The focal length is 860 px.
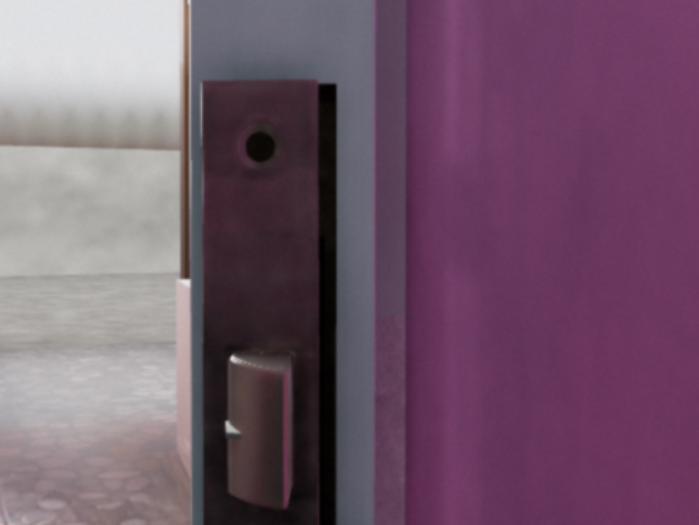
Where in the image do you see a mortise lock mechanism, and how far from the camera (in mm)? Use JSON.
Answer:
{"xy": [283, 318], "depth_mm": 152}

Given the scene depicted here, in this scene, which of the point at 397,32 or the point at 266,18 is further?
the point at 397,32

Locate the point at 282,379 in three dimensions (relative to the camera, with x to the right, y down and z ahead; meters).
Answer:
(-0.011, 0.019, 0.141)

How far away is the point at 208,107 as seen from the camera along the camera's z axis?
15.0 centimetres

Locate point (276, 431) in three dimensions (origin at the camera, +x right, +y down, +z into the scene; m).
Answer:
(-0.012, 0.028, 0.141)

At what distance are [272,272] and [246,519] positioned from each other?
0.044m

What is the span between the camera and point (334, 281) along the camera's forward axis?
17.5 centimetres

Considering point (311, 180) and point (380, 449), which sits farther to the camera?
point (380, 449)

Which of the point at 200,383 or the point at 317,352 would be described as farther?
the point at 200,383

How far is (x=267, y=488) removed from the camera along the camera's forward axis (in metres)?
0.142

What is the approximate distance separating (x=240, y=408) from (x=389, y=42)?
0.865 metres

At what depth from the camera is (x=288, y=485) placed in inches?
5.65

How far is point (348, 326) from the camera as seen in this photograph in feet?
0.567

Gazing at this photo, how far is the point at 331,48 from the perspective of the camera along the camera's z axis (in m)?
0.170

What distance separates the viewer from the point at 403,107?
0.977 m

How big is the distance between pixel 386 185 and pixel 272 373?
33.05 inches

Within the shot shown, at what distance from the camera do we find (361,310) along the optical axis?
0.566 ft

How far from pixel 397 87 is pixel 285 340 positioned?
2.790 ft
